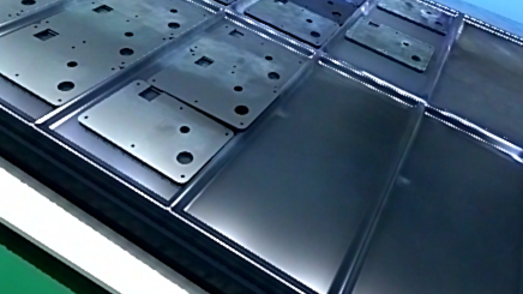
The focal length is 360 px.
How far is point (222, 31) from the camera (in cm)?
26.6
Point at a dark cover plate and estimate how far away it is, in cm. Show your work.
Location: (398, 52)
Edges: (351, 26), (428, 61)
Size in the image = sqrt((428 - 351)**2 + (61 - 26)**2) = 85 px
True size ~ 7.0 cm
Distance = focal length * true size / size in the image = 360 * 7.0 / 85 = 29.6 cm
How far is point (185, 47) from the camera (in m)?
0.251
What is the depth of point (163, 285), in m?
0.172
